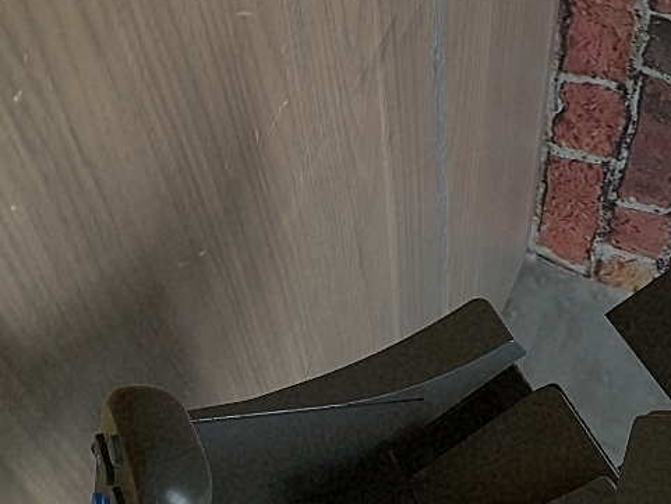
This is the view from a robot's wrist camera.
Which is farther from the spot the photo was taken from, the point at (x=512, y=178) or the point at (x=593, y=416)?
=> point at (x=593, y=416)
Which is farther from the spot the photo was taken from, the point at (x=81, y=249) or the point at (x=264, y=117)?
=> point at (x=264, y=117)
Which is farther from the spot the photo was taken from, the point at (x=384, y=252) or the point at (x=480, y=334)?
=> point at (x=384, y=252)
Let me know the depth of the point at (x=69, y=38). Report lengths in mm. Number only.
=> 319
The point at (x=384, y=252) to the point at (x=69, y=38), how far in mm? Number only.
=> 444
